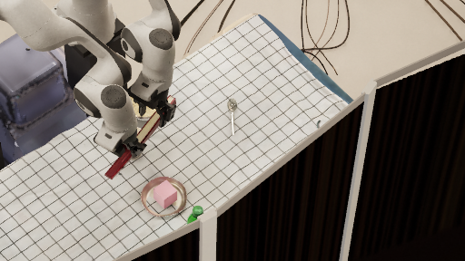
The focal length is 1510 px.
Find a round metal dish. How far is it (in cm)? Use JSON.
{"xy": [181, 207], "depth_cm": 442.3}
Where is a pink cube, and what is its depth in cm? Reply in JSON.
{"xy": [165, 193], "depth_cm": 439.2}
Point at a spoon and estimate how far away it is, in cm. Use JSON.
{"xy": [232, 104], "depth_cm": 463.9}
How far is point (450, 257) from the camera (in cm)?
440.1
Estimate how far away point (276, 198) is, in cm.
342.9
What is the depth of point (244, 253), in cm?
350.3
